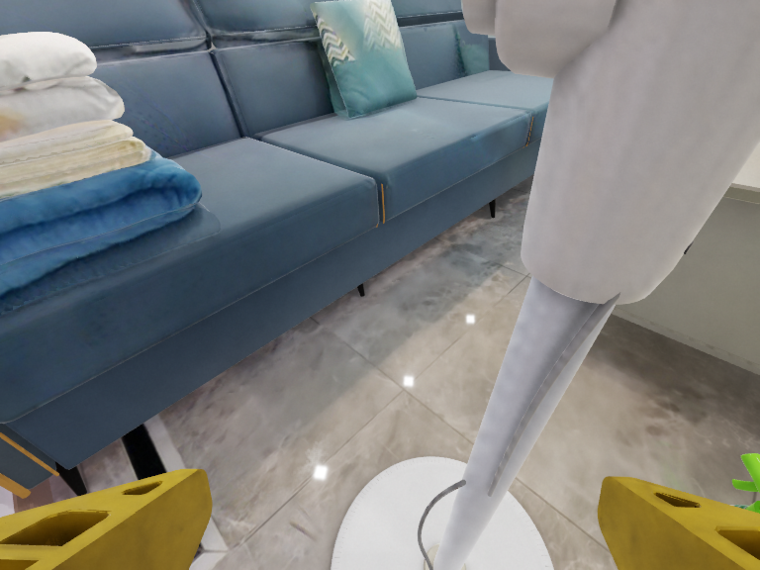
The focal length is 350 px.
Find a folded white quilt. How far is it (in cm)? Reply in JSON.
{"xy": [40, 98], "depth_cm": 46.3}
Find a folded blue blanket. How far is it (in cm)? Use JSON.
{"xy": [72, 232], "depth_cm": 50.8}
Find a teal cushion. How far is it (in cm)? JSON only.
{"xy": [361, 82], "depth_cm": 130.3}
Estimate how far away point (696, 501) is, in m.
0.066
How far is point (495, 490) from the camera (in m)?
0.286
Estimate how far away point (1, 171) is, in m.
0.456
